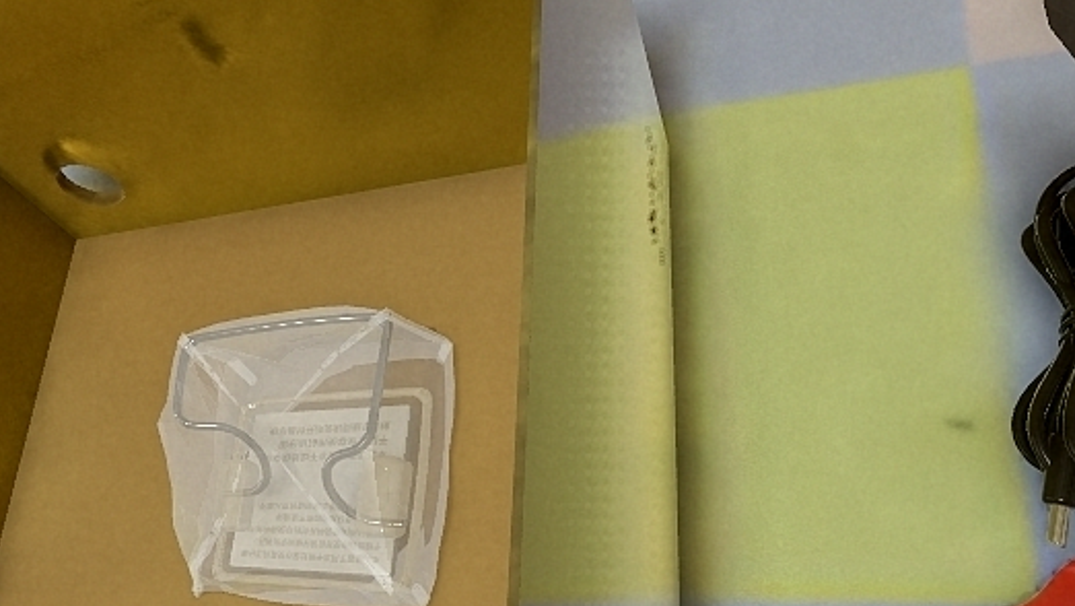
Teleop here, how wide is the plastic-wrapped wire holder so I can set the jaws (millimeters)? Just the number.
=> 75
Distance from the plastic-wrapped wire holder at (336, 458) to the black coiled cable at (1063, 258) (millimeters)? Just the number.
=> 174
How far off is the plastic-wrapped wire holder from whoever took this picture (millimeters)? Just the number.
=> 243
